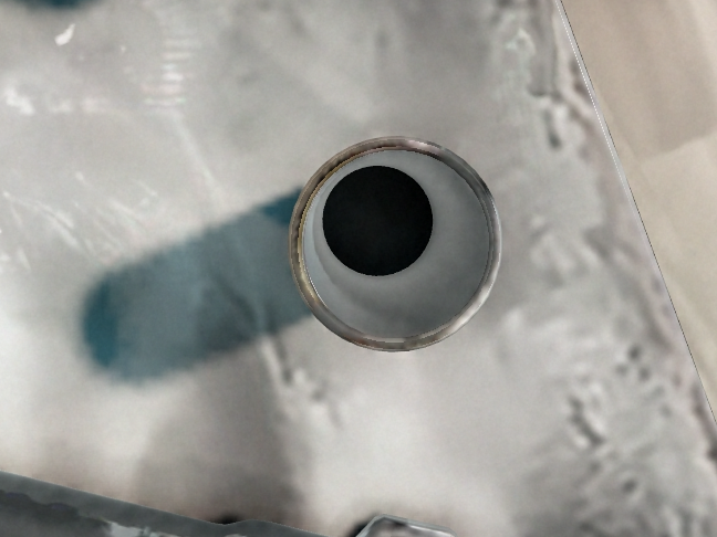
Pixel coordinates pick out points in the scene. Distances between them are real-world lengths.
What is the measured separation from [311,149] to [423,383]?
46 millimetres

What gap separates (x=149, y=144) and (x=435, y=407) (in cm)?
6.8

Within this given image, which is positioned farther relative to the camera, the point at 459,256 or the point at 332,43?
the point at 332,43

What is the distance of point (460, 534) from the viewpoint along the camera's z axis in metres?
0.17

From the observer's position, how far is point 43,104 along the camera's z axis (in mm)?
165

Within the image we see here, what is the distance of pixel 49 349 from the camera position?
168 millimetres

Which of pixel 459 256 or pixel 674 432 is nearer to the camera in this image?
pixel 459 256

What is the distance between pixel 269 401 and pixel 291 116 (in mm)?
50

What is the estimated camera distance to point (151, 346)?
168 millimetres

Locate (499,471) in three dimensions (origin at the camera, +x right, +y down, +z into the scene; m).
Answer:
(0.025, 0.036, 0.171)

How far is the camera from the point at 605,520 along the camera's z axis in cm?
17.1

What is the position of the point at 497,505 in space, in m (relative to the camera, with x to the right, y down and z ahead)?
(0.025, 0.042, 0.171)

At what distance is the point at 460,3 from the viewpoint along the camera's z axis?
0.16m

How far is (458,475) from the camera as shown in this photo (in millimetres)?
171

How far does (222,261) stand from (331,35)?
0.04 m

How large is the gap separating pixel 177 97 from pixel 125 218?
0.075 feet

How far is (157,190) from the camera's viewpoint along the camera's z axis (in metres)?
0.17

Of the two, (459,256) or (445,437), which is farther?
(445,437)

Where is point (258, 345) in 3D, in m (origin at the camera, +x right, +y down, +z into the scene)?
(-0.018, 0.014, 0.168)

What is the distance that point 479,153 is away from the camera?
16.6cm

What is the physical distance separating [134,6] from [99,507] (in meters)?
0.09
